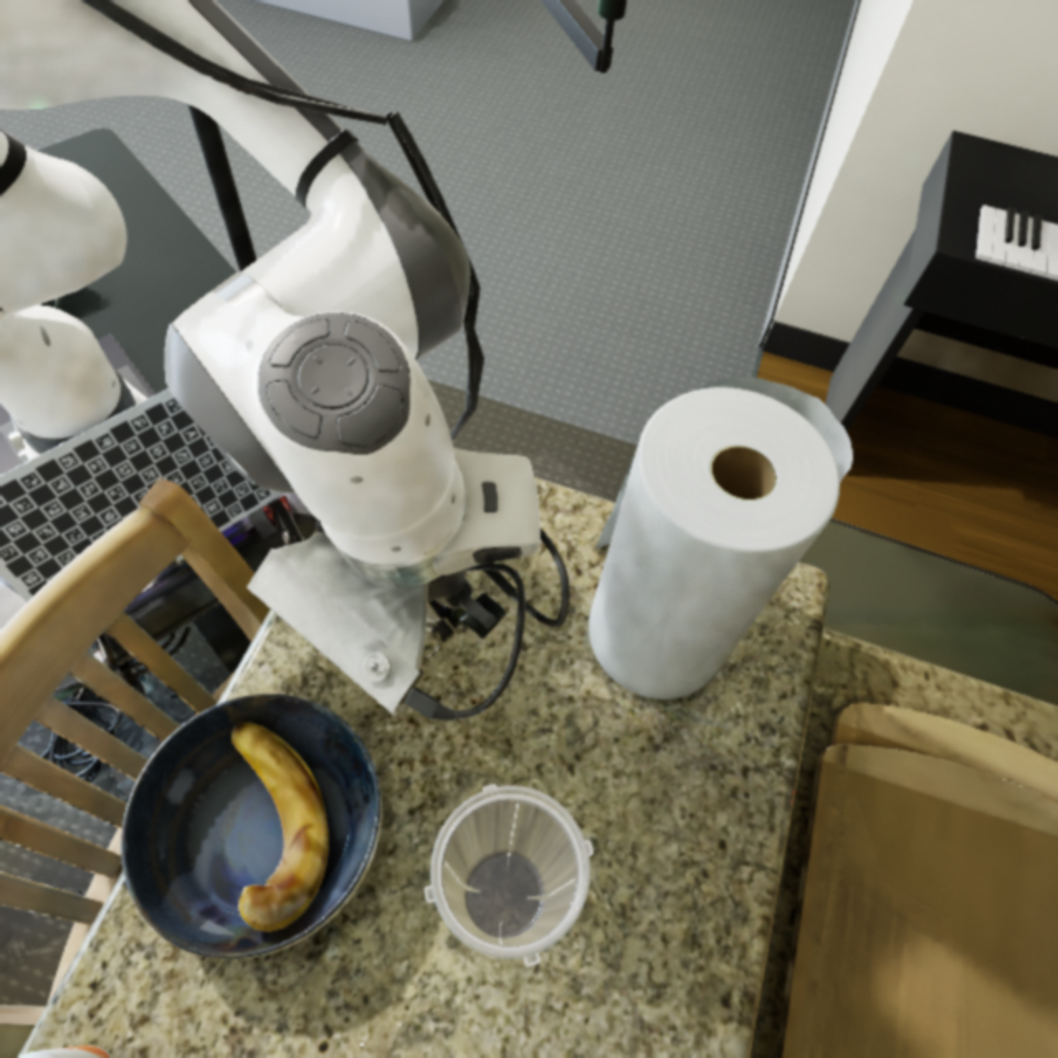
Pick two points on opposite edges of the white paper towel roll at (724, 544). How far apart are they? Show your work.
True size ≈ 12.9 cm
Edge pixels: (616, 500), (789, 571)
Size in the image = √((789 - 616)² + (571 - 500)²) = 187 px
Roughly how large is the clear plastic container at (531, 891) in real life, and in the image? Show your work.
True size ≈ 9.8 cm
Edge pixels: (453, 932), (567, 811)
Size in the image = √((567 - 453)² + (932 - 811)²) = 166 px
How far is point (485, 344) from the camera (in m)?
2.21
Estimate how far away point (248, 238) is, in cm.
111.2
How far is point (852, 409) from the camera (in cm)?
184.5
